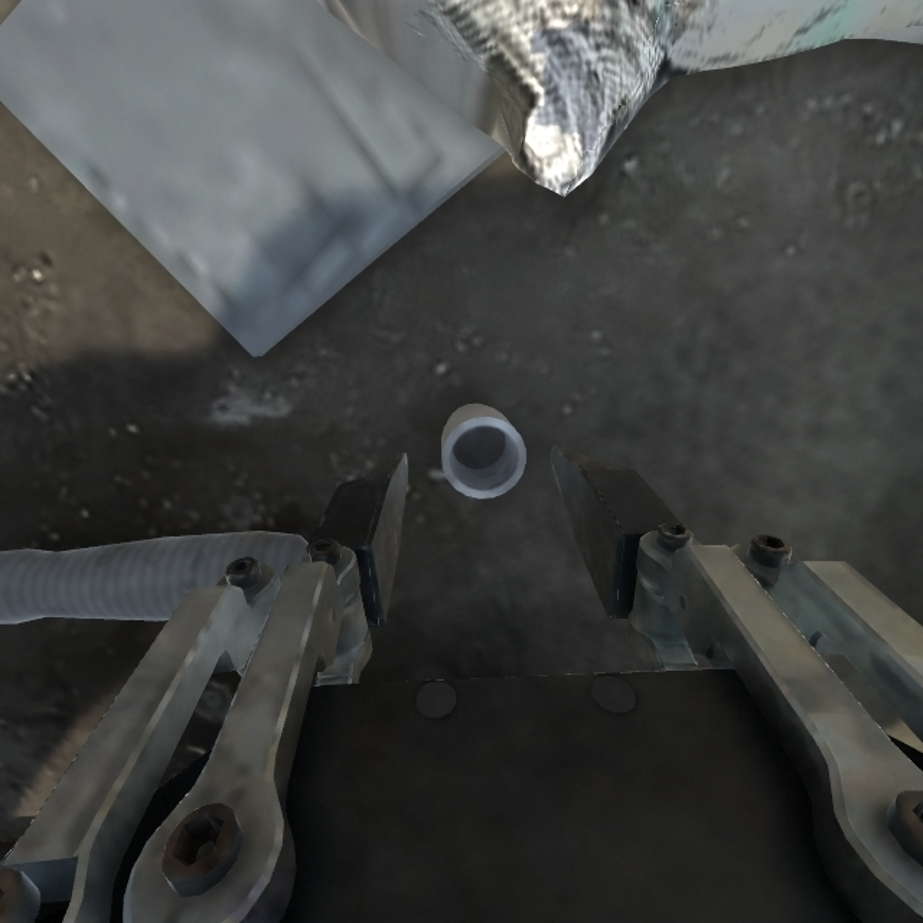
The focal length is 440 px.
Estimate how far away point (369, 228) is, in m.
0.152
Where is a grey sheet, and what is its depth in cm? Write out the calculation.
Pixel: (336, 157)
Endpoints: (119, 220), (327, 11)
Span in the image = sqrt((327 - 119)**2 + (220 - 11)**2) = 295 px
True span ~ 9.6 cm
Depth = focal length * true span / span in the image = 440 * 9.6 / 295 = 14.3 cm
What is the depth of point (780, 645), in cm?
4.6
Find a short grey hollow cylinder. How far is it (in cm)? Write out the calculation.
Pixel: (489, 470)
Endpoints: (483, 405), (483, 498)
Span in the image = 498 - 405 = 93 px
True span ~ 3.2 cm
Depth = focal length * true span / span in the image = 440 * 3.2 / 93 = 15.1 cm
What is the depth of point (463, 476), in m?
0.149
